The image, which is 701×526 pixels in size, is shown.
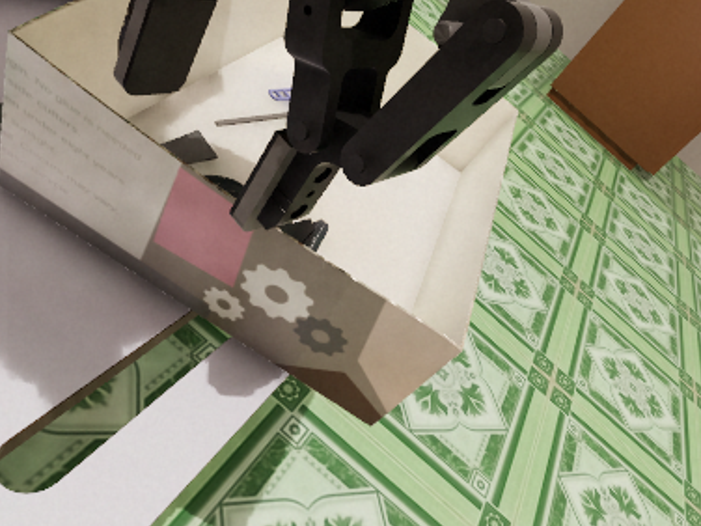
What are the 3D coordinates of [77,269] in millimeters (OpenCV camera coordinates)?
(-111, 2, 265)

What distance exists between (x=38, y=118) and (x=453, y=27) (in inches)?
7.00

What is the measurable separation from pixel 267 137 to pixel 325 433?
0.323m

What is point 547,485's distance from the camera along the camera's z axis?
2.316ft

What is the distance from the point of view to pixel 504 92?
0.459 ft

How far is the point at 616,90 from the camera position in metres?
1.755

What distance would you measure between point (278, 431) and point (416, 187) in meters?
0.272

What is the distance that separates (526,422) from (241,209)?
676 mm

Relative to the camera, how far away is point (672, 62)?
164.9 centimetres

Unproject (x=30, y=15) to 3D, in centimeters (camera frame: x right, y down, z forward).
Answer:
(-17.5, -13.8, 35.7)

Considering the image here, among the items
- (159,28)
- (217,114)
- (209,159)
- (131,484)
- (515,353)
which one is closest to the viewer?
(159,28)

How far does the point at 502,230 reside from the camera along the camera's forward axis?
1081 millimetres

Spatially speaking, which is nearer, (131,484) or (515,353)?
(131,484)

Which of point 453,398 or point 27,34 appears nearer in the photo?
point 27,34

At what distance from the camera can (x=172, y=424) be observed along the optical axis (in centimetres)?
24.1

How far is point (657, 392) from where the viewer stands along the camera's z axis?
39.06 inches

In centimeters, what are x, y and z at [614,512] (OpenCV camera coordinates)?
(34.1, 32.2, 73.6)

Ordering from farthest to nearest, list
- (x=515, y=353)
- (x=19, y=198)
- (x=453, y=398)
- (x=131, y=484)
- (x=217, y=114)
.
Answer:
1. (x=515, y=353)
2. (x=453, y=398)
3. (x=217, y=114)
4. (x=19, y=198)
5. (x=131, y=484)

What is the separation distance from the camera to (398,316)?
0.761 ft

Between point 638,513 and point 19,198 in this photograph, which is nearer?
point 19,198

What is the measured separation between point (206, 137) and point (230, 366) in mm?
155

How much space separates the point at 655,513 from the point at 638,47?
4.669ft

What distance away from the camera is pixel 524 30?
4.45 inches
